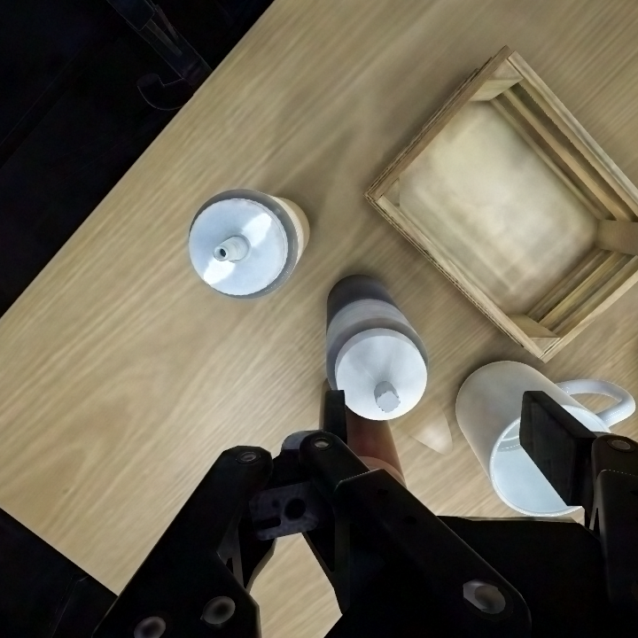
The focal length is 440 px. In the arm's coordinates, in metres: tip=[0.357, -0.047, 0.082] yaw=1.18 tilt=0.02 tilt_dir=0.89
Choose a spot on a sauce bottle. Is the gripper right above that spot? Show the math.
Sauce bottle: at (354, 314)
Where the gripper would land: (416, 381)
Error right in the image ≈ -0.025 m
Error up in the image ≈ 0.022 m
Image right, in the arm's axes = (cos(yaw), sin(yaw)) = (cos(1.18), sin(1.18)) = (0.381, 0.925)
Image up, in the arm's axes = (-sin(yaw), cos(yaw)) = (-0.925, 0.381)
Move = error right × image right + error up × image up = -0.025 × (0.381, 0.925) + 0.022 × (-0.925, 0.381) = (-0.030, -0.015) m
Target = tip + move = (0.357, -0.047) + (-0.030, -0.015) = (0.327, -0.062) m
Distance to move = √((-0.030)² + (-0.015)²) = 0.034 m
Lined up (within 0.02 m)? 0.034 ≥ 0.02, so no
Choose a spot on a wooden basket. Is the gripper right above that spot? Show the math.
Wooden basket: at (552, 206)
Where the gripper would land: (416, 381)
Error right in the image ≈ 0.125 m
Error up in the image ≈ 0.072 m
Image right, in the arm's axes = (cos(yaw), sin(yaw)) = (cos(1.18), sin(1.18)) = (0.381, 0.925)
Image up, in the arm's axes = (-sin(yaw), cos(yaw)) = (-0.925, 0.381)
Move = error right × image right + error up × image up = 0.125 × (0.381, 0.925) + 0.072 × (-0.925, 0.381) = (-0.019, 0.143) m
Target = tip + move = (0.357, -0.047) + (-0.019, 0.143) = (0.338, 0.096) m
Distance to move = √((-0.019)² + 0.143²) = 0.144 m
Lined up (within 0.02 m)? 0.144 ≥ 0.02, so no
